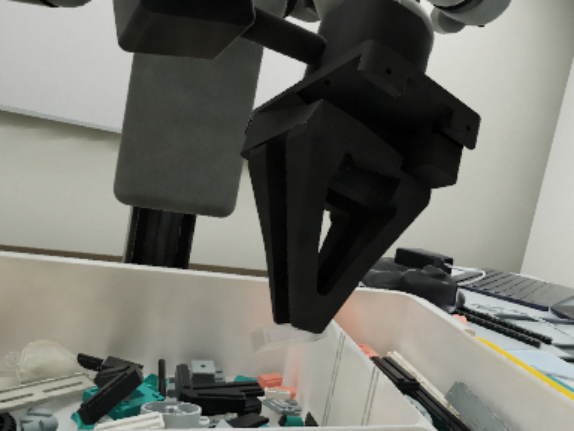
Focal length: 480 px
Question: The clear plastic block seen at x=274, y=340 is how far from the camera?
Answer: 0.183 m

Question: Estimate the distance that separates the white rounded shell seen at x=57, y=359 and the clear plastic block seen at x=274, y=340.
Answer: 0.192 m

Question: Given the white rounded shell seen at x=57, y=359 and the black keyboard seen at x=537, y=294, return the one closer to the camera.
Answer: The white rounded shell

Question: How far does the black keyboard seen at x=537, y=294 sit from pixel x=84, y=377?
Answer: 0.828 m

